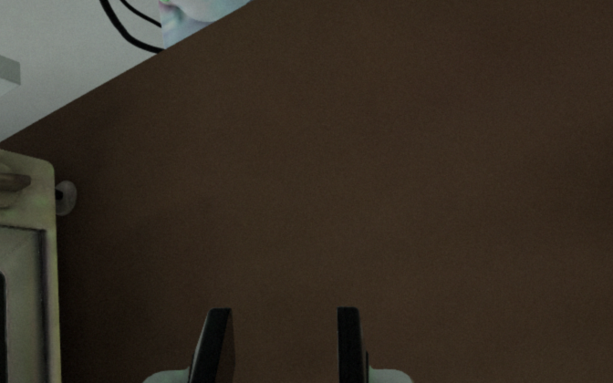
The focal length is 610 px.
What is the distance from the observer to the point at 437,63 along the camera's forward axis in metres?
0.399

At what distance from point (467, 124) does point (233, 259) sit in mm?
196

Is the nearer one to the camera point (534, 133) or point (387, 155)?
point (534, 133)

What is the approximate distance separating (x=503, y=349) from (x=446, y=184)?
0.103 meters

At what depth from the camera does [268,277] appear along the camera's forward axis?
1.436 ft

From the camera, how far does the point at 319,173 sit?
0.431m

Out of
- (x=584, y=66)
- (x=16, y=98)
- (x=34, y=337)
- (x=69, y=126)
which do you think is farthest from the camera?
(x=16, y=98)

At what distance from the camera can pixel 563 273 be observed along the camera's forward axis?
1.105ft

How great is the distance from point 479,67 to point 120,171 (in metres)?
0.319

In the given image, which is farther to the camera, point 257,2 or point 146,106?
point 146,106

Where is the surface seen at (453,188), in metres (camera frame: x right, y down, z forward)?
(0.091, -0.002, 0.378)

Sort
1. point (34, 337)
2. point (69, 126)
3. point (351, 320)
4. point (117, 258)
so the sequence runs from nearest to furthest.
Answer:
point (351, 320) < point (34, 337) < point (117, 258) < point (69, 126)

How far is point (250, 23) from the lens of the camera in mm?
491

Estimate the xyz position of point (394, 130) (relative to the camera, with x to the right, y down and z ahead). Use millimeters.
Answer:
(59, -40, 406)

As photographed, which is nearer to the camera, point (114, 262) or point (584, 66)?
point (584, 66)

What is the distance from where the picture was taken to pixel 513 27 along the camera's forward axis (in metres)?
0.377

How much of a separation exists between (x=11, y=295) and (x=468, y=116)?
0.361 m

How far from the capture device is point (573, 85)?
35.2 centimetres

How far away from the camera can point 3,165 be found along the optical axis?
49.0cm

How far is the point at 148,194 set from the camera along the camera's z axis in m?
0.516

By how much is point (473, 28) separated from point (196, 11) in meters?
0.351

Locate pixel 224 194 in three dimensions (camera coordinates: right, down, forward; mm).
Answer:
(-63, 2, 472)
